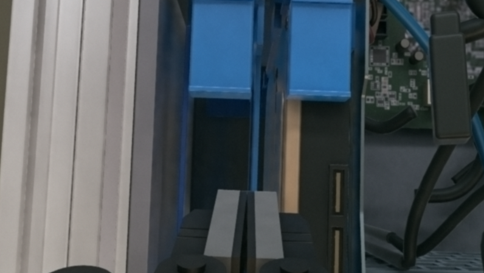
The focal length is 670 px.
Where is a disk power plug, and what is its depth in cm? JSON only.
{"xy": [449, 47], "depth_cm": 14.2}
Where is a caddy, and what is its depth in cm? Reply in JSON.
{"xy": [216, 61], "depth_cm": 19.5}
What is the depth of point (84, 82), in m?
0.366
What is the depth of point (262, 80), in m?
0.355
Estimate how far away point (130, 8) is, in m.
0.371
